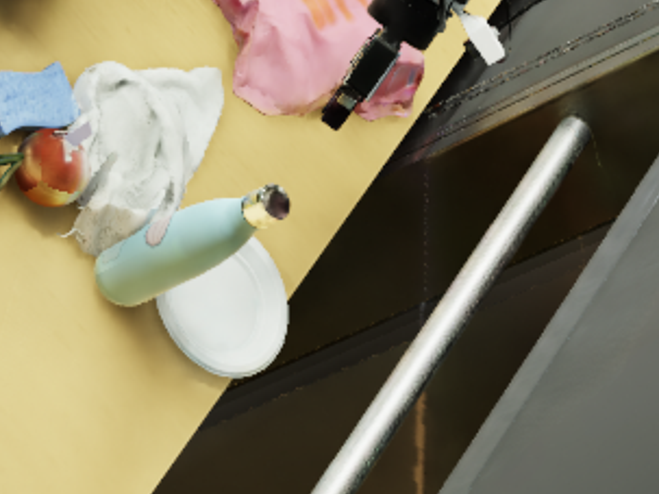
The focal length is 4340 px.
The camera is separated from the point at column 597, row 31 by 4.64 m.
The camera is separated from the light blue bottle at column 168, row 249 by 4.30 m.
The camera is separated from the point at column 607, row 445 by 3.71 m.
